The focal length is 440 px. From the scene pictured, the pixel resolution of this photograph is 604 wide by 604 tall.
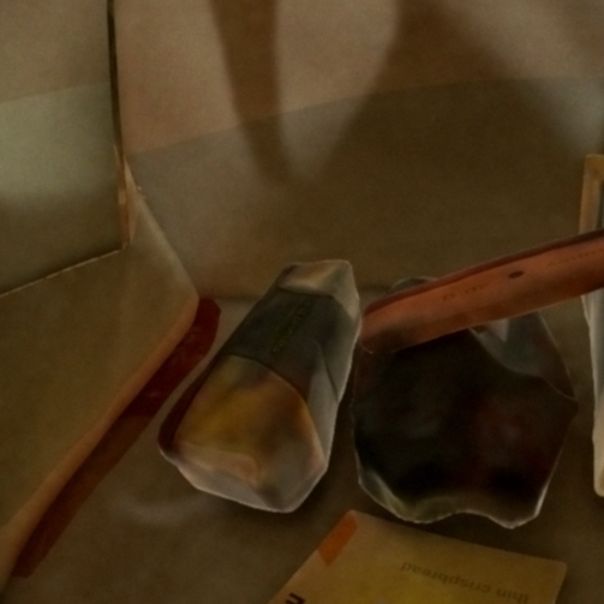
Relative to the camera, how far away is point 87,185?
0.165 meters

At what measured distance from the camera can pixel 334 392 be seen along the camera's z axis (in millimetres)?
220

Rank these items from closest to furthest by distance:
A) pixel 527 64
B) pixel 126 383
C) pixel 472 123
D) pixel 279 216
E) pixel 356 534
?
pixel 356 534
pixel 527 64
pixel 472 123
pixel 126 383
pixel 279 216

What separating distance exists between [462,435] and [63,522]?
227mm

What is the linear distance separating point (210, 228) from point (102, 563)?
0.817ft

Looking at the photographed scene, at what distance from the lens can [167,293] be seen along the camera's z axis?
0.284 metres

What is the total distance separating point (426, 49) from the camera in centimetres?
22.8

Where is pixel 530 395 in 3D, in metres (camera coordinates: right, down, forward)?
(0.090, 0.038, 0.155)

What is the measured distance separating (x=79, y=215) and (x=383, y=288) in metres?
0.237

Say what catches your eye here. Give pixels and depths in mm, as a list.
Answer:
- orange snack bar (459,297): 156 mm

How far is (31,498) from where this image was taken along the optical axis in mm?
193

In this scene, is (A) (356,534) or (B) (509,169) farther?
(B) (509,169)

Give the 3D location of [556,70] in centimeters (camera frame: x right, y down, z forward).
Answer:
(14.7, -14.0, 20.3)

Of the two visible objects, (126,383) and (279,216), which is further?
(279,216)

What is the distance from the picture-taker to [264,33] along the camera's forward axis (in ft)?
0.770

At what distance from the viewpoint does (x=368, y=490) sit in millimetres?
154

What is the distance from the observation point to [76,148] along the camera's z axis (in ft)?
0.507

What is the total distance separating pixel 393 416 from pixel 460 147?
188 mm
